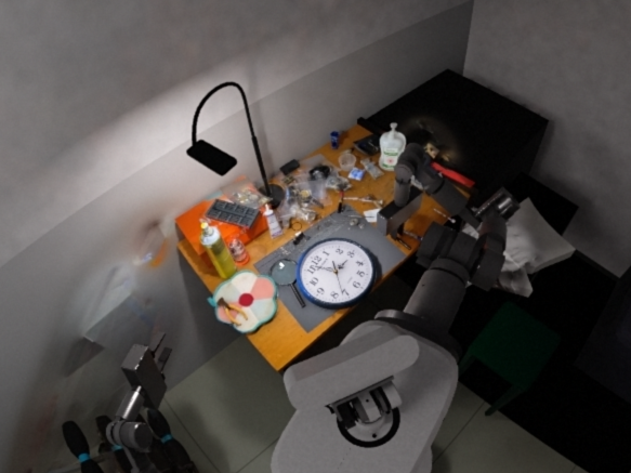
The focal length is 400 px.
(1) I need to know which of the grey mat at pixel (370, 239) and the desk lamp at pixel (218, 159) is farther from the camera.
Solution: the grey mat
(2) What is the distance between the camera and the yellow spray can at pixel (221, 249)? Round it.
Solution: ~1.2 m
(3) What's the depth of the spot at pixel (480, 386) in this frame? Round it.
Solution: ~1.9 m
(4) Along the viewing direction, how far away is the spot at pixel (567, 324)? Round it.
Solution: ~2.0 m
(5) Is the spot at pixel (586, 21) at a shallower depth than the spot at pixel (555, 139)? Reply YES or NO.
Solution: YES
